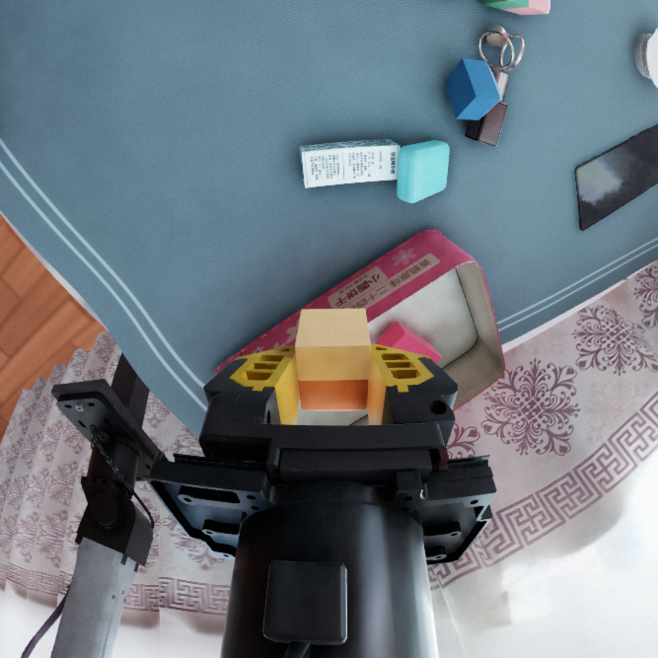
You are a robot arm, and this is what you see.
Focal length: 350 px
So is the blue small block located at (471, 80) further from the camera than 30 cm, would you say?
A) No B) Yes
A
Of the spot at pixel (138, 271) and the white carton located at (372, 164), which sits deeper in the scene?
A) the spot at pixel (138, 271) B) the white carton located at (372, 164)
A
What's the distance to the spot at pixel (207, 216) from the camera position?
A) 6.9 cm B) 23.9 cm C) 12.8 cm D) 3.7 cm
B
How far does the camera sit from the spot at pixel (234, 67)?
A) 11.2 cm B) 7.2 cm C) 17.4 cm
C
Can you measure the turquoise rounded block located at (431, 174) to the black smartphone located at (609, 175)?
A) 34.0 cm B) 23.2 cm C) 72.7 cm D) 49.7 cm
B
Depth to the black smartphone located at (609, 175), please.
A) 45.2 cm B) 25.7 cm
B
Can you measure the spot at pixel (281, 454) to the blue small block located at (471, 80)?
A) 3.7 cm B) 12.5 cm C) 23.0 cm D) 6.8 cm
C
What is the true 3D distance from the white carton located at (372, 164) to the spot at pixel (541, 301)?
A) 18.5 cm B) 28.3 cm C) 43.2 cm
B
